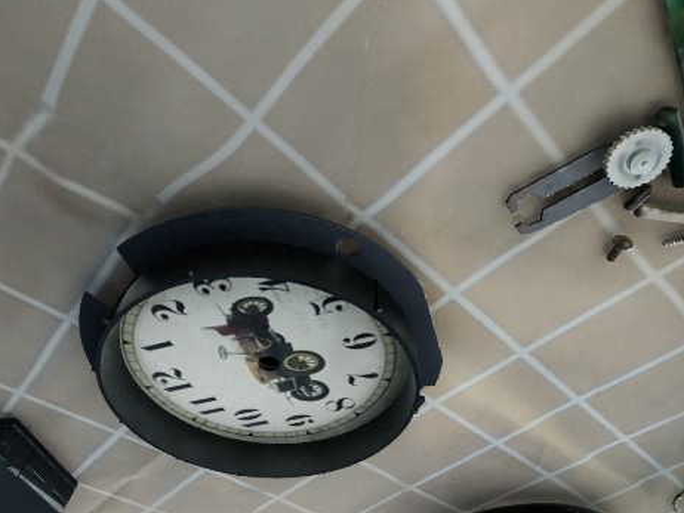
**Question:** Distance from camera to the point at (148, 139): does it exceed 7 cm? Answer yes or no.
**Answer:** Yes

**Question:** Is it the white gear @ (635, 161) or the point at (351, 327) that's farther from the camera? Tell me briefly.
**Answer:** The point at (351, 327), by depth.

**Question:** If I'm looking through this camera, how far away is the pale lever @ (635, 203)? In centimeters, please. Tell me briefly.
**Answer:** Roughly 11.4 cm from the viewpoint.

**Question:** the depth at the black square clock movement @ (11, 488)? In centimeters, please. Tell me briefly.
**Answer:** Roughly 18.5 cm.

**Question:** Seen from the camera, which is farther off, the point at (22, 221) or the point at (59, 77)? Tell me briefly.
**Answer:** Looks like the point at (22, 221).

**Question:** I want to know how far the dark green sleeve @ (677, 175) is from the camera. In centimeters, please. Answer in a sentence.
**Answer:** It's 10.8 cm away.

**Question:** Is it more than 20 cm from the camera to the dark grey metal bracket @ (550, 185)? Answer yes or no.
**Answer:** No

